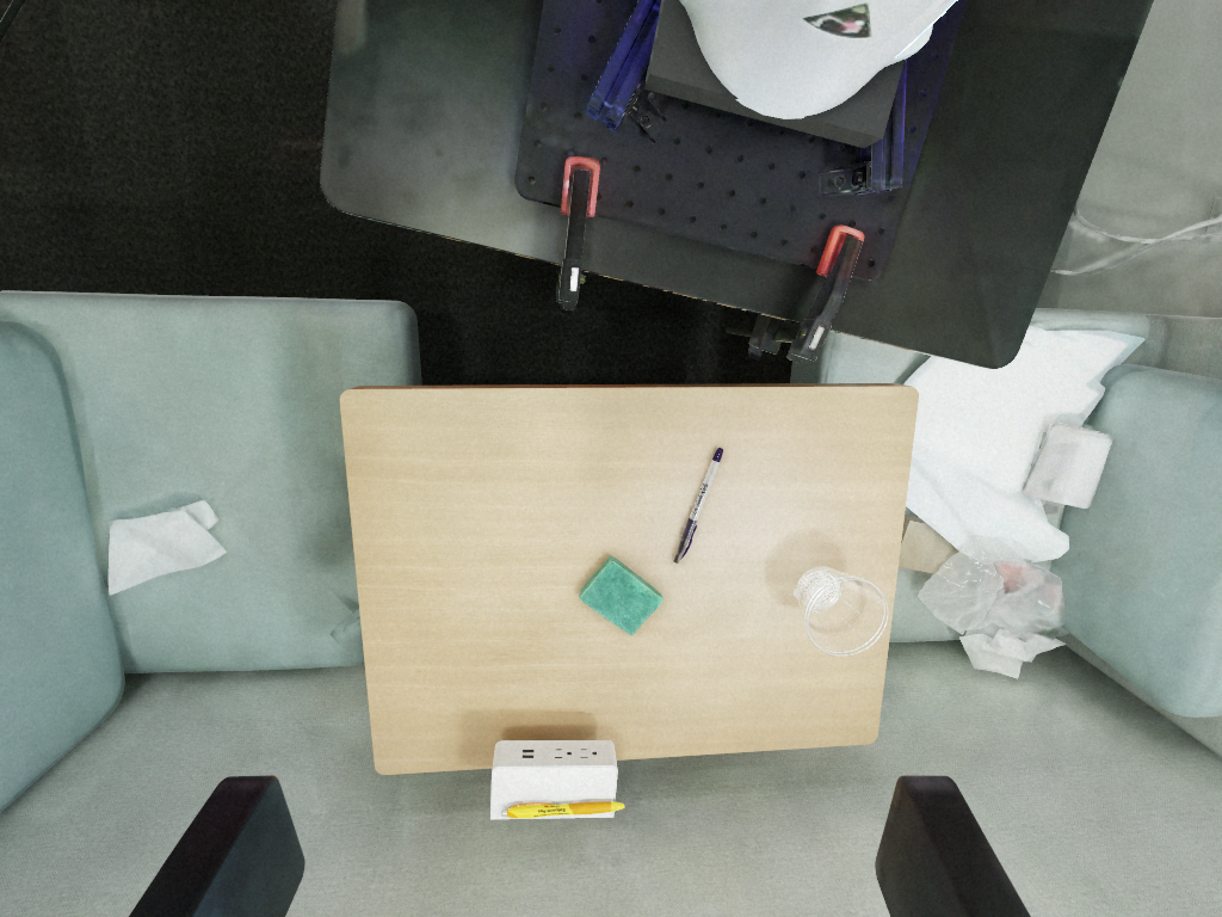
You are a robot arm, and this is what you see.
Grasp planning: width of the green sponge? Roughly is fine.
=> Just about 0.08m.
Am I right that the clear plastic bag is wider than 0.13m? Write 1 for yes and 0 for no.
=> 1
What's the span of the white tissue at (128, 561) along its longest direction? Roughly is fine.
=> It's 0.16m long.
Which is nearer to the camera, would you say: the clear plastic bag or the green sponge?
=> The green sponge is the nearer one.
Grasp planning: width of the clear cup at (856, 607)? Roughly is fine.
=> I'd put it at 0.10m.
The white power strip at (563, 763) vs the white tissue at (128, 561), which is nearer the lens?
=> It looks like the white power strip is nearer.
